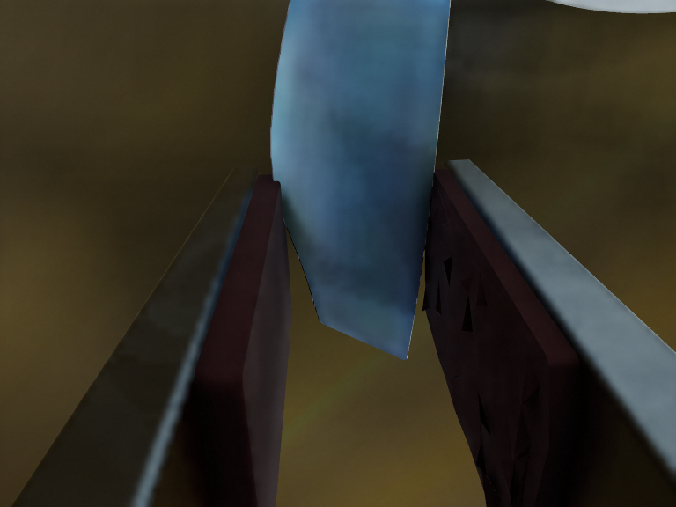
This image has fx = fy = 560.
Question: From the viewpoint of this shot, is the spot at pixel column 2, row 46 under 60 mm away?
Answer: nope

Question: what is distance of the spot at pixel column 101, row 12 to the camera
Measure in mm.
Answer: about 131 mm

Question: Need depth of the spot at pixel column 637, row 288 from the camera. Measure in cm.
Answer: about 16.5 cm

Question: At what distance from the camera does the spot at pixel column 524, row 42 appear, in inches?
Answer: about 5.3 in

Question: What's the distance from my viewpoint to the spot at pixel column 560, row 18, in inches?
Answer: about 5.2 in

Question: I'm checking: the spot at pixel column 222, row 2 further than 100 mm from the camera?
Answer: yep

